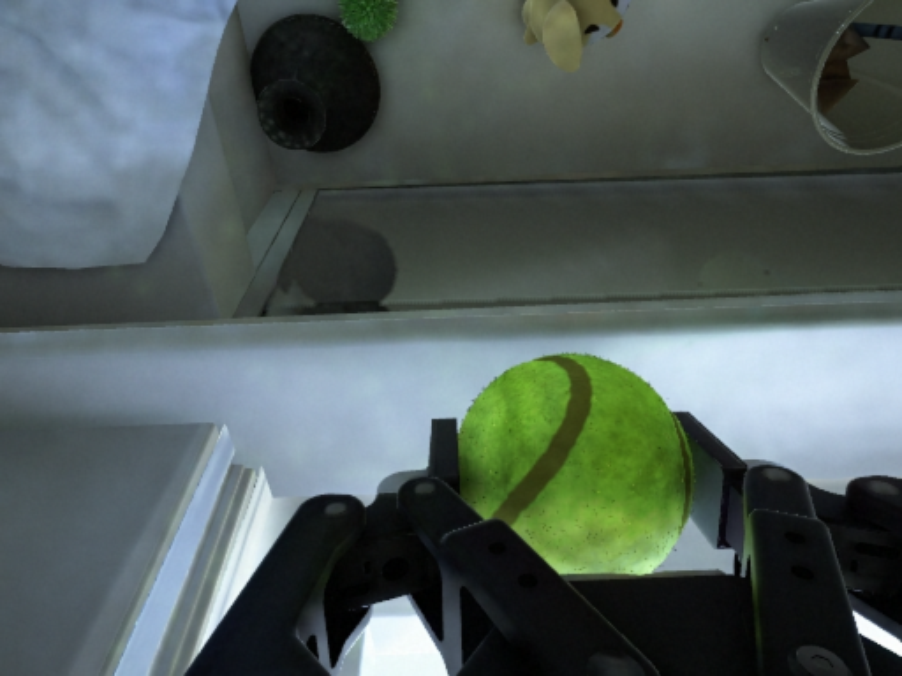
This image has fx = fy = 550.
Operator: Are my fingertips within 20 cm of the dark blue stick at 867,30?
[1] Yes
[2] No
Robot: 2
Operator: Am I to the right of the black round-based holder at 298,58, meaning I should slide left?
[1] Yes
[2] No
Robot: 1
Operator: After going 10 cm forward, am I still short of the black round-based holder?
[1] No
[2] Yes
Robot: 2
